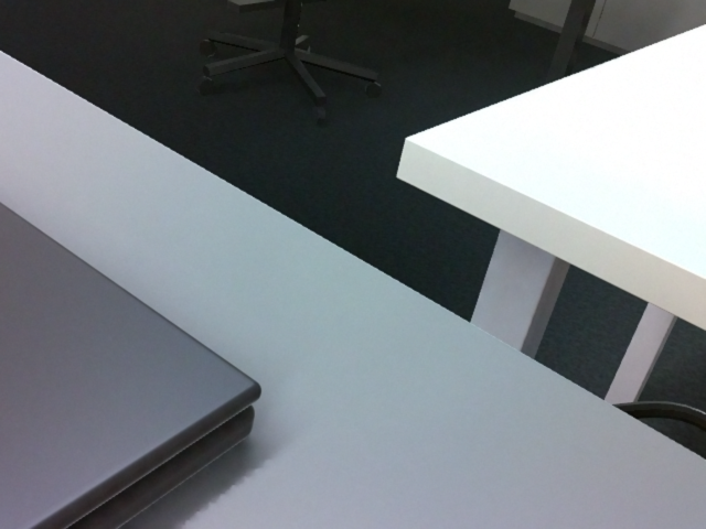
Which is at a greater distance from the camera, pixel column 406, row 144 or pixel column 280, row 413?
Pixel column 406, row 144 lies farther out.
Tell me how far it is between pixel column 494, row 327 and pixel column 327, row 279.
Approximately 427 mm.
dist pixel column 406, row 144 to pixel column 280, row 413?
That's roughly 413 mm.
